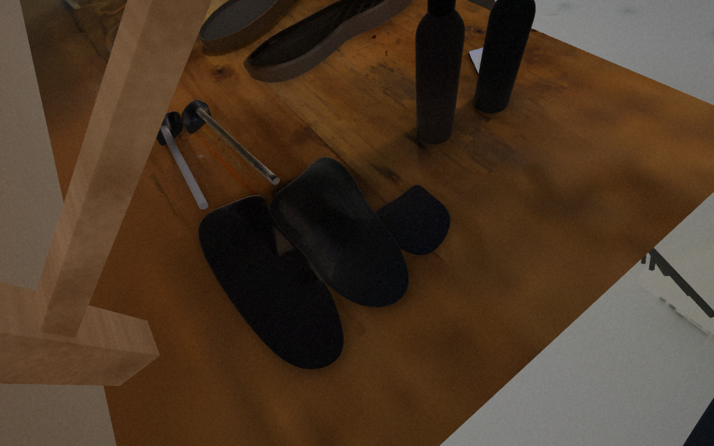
Can you tell me which is farther away, the black shoe tree located at (x=251, y=254) or the spot at pixel (x=445, y=43)? Answer in a sentence.
Answer:
The black shoe tree located at (x=251, y=254) is further.
i need the depth for the spot at pixel (x=341, y=243)
Answer in a sentence.
Answer:
I'd say 0.290 metres.
does the spot at pixel (x=309, y=44) exceed 0.7 metres in distance from the camera
Return a boolean.
Answer:
false
Which is closer: the shoe sole located at (x=309, y=47), the black bottle located at (x=506, y=55)? Tell me briefly.
Answer:
The black bottle.
the depth at the spot at pixel (x=329, y=179)? Tell me briefly.
Answer:
Approximately 0.325 metres.
What distance is there between the spot at pixel (x=309, y=44) and the shoe sole located at (x=309, y=47)? Tell me briefly.
Answer:
Best guess: 0.006 metres.
From the camera, how far is the spot at pixel (x=434, y=109)? Answer in a sentence.
Answer:
Its depth is about 0.305 metres.
